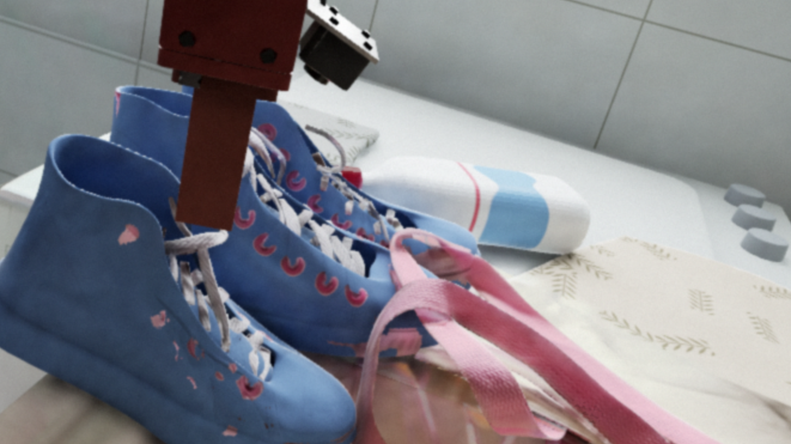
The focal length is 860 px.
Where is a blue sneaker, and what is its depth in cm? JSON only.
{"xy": [260, 405], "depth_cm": 44.0}
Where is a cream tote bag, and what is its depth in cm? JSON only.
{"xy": [786, 419], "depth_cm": 56.0}
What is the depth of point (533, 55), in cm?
114.9
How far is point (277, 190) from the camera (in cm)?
53.8
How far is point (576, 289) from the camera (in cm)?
67.9
